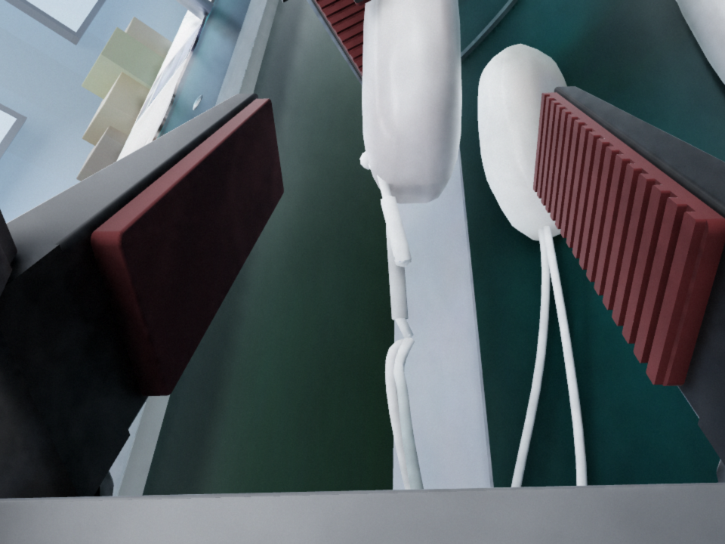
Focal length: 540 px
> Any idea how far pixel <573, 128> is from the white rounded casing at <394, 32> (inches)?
approximately 3.0 inches
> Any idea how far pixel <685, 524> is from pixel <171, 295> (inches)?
approximately 2.3 inches
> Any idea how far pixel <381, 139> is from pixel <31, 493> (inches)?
approximately 4.8 inches
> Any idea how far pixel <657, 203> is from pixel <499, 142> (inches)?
approximately 5.5 inches
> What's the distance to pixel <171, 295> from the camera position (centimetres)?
approximately 6.6 centimetres
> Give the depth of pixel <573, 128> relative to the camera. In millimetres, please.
approximately 89 millimetres
